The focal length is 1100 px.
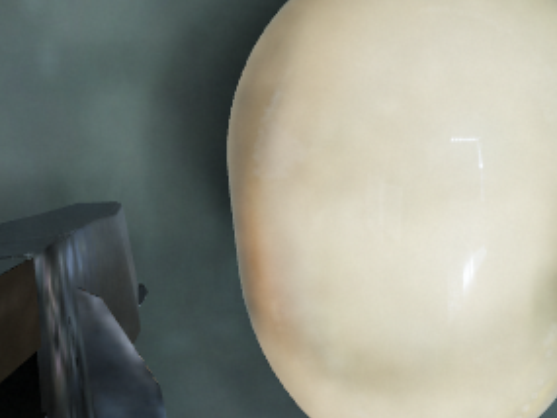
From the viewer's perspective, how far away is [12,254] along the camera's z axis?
9.9cm

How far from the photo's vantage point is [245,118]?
0.11m

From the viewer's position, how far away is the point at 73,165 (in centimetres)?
14.7

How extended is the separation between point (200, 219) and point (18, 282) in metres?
0.05

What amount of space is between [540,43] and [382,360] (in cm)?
3.4

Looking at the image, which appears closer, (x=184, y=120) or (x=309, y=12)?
(x=309, y=12)

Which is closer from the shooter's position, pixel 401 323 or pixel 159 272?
pixel 401 323

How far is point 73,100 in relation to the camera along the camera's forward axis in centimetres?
14.4

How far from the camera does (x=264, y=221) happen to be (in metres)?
0.11

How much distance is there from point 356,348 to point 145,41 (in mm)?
54

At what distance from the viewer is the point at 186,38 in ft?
0.46

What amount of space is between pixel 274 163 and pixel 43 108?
0.161 feet

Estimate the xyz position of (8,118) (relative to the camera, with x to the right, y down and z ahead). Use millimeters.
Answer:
(-35, -12, 146)

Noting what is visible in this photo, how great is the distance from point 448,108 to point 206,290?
6.3 centimetres

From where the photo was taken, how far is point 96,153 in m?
0.15

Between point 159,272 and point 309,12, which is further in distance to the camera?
point 159,272

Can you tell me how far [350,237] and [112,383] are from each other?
0.094 feet

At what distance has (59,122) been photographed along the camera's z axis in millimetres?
145

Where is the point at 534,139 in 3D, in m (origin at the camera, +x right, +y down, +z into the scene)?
(0.024, -0.006, 0.100)

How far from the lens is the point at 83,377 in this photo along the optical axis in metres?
0.11

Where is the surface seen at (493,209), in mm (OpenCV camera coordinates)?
(20, 0, 100)
